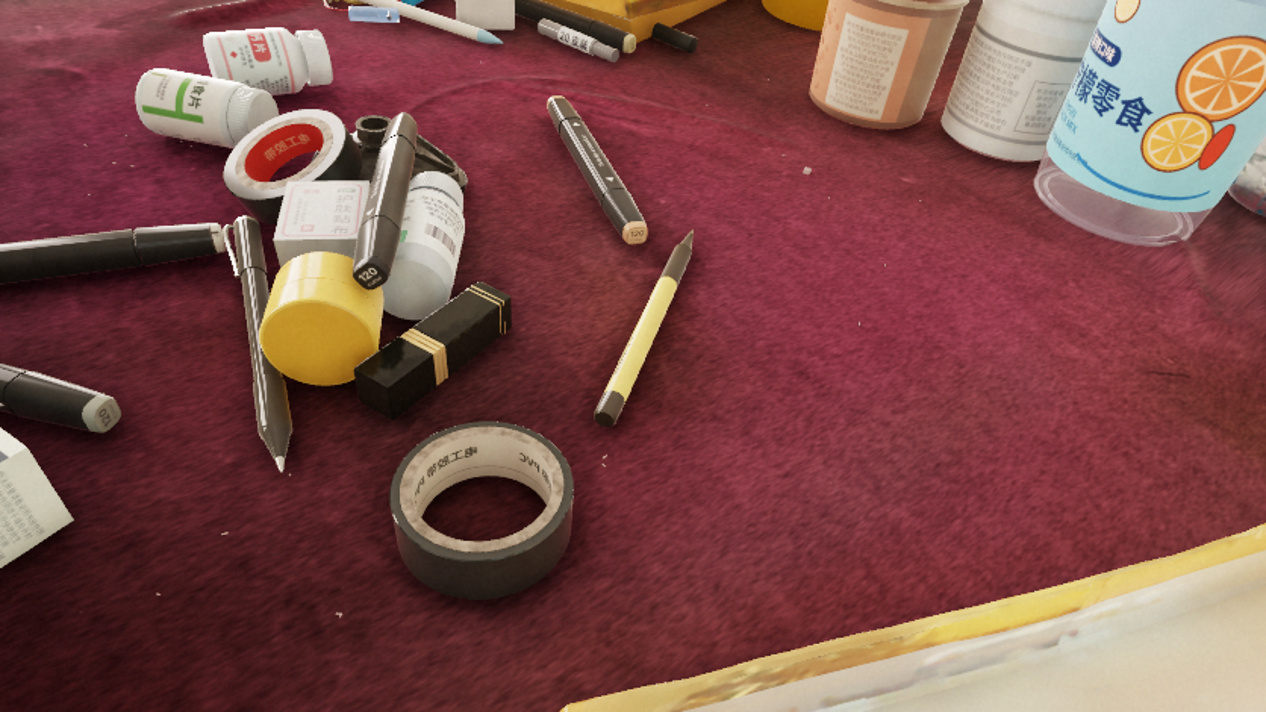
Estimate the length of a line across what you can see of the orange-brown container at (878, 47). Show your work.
Physical size ≈ 8.0 cm
Edge pixels: (821, 37), (943, 60)
Apparent size = √((943 − 821)² + (60 − 37)²) = 124 px
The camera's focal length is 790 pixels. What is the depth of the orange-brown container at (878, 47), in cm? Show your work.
Distance = focal length × physical size / apparent size = 790 × 8.0 / 124 = 51.0 cm
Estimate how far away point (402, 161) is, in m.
0.359
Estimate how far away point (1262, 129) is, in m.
0.409
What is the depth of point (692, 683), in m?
0.196
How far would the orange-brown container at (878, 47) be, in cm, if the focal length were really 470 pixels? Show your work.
Distance = focal length × physical size / apparent size = 470 × 8.0 / 124 = 30.3 cm
